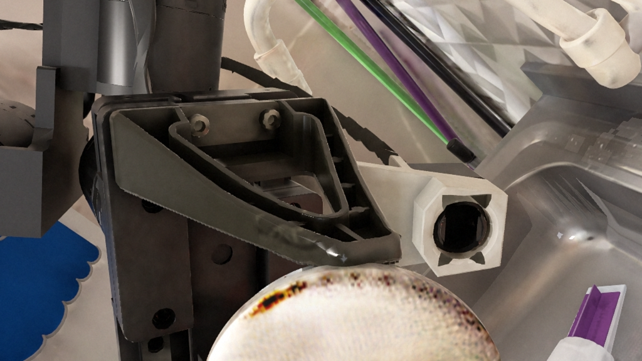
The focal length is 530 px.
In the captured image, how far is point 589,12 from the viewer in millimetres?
314

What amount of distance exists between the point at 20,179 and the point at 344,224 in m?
0.157

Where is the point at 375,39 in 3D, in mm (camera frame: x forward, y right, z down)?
(967, 100, -258)

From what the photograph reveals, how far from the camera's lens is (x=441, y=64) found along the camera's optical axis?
97.1 cm

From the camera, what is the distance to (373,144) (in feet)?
1.003

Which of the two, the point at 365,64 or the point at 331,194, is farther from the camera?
the point at 365,64

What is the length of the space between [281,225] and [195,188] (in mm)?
25

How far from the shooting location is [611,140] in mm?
583

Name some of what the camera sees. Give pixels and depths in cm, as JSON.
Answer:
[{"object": "black-capped pole", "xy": [466, 157], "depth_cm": 90.0}, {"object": "steel sink bowl", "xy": [515, 215], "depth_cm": 70.8}, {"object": "green broom handle", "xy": [322, 19], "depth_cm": 103.1}, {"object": "purple broom handle", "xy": [363, 23], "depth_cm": 95.6}, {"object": "black mop handle", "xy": [403, 34], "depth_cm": 95.9}]

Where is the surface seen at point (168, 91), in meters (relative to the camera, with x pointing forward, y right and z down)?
(0.219, -0.063, -0.037)

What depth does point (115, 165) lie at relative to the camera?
0.135 meters

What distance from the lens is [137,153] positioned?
4.95 inches

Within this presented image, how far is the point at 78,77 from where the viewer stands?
22.0 cm

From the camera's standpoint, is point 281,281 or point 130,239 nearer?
point 281,281

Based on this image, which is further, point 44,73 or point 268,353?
point 44,73

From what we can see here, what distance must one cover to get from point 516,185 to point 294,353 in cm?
65.4

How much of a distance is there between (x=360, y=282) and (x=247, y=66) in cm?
23.6

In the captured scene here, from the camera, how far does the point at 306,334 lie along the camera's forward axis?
9.2 centimetres
